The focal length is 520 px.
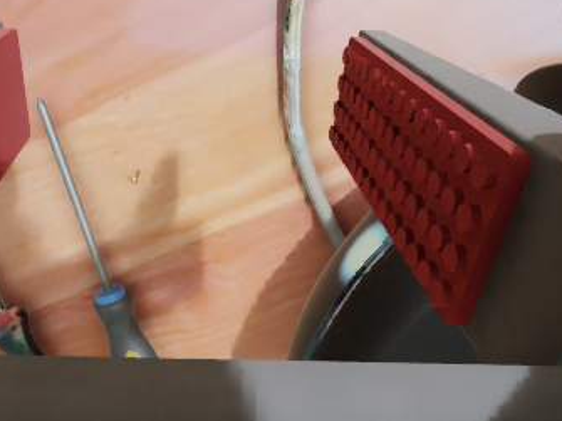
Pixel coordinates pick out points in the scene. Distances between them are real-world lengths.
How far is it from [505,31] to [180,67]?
0.143m

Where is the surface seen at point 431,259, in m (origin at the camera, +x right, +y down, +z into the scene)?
(0.018, 0.006, 0.068)

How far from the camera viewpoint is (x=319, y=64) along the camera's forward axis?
242mm

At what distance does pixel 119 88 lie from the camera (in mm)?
232

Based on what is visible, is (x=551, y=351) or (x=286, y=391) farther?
(x=551, y=351)

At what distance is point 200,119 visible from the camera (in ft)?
0.797

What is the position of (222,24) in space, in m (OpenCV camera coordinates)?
(-0.027, -0.083, 0.230)

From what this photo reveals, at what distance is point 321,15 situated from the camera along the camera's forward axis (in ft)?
0.772

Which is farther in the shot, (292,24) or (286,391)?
(292,24)

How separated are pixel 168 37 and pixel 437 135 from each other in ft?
0.622

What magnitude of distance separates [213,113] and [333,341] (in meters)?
0.117

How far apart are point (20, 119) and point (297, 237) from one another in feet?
0.624

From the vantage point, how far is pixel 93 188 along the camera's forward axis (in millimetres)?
247

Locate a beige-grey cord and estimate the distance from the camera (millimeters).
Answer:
(329,223), 260 millimeters

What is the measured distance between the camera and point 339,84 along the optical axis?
0.103 m

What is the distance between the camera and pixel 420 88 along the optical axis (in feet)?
0.239

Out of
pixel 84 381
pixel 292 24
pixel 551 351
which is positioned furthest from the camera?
pixel 292 24

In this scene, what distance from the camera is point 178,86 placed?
23.6 centimetres

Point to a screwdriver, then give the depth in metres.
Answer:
(119, 304), 0.251 metres
